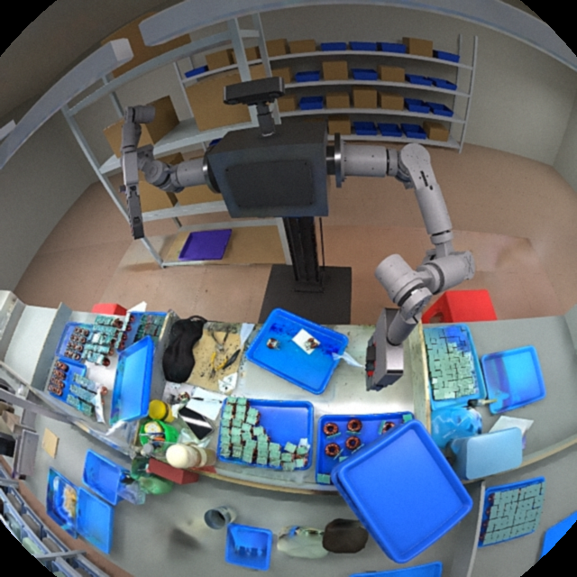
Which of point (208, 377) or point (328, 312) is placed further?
point (328, 312)

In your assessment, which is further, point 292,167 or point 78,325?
point 78,325

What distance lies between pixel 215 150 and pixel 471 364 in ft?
3.697

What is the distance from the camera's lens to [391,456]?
497 millimetres

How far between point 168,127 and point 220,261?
4.037 feet

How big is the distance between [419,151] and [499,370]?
0.878m

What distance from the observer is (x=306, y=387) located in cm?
84.5

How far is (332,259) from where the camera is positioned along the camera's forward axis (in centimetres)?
213.9

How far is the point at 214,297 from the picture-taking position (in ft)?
6.884

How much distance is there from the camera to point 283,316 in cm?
104.8

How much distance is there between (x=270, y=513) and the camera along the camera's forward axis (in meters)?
0.618

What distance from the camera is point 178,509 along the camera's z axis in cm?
63.2

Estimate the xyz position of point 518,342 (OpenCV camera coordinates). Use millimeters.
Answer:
(1014, 236, 781)

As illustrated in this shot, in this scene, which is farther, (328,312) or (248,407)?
(328,312)

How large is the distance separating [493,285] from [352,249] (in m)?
1.341

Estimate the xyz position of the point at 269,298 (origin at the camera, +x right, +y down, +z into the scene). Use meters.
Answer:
(-0.115, 0.062, 1.513)

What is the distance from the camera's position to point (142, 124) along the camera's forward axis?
120.9 cm

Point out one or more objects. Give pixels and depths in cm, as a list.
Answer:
- blue tray (281, 360): 94.3 cm
- black bag (189, 330): 99.2 cm
- storage box (473, 459): 44.8 cm
